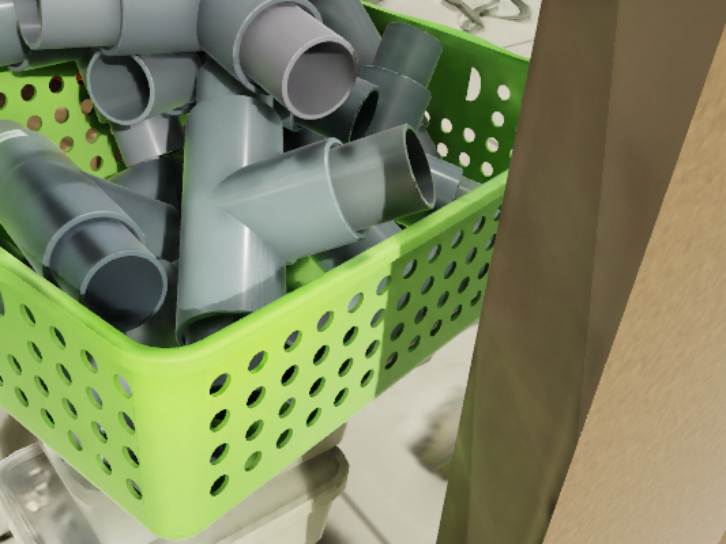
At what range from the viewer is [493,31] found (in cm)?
124.5

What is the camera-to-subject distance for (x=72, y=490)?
41.9 centimetres

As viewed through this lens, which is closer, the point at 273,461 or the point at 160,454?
the point at 160,454

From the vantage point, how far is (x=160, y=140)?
403 mm

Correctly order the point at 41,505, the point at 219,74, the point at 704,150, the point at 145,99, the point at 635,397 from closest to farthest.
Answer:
the point at 704,150, the point at 635,397, the point at 219,74, the point at 145,99, the point at 41,505

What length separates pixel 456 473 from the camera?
0.915ft

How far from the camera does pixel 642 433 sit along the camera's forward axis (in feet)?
0.800

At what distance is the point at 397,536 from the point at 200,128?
0.334 m

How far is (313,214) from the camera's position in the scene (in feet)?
0.998

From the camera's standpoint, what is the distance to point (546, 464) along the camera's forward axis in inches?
8.95

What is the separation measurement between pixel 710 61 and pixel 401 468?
0.495 metres

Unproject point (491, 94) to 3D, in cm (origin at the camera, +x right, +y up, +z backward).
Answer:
(6.7, 9.3, -46.7)

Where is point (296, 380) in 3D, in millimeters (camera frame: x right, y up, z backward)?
(-22, -35, -294)

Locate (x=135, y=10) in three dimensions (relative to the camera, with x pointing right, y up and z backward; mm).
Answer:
(-79, 91, -314)

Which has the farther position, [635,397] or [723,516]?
[723,516]

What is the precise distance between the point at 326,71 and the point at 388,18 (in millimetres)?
182

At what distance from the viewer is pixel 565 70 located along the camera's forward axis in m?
0.184

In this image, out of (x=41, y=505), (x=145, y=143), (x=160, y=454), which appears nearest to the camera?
(x=160, y=454)

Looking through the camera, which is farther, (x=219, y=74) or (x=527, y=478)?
(x=219, y=74)

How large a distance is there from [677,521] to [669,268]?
18.5cm

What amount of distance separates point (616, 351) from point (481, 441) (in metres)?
0.072

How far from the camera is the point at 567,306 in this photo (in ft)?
0.667

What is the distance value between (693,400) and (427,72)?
238 mm
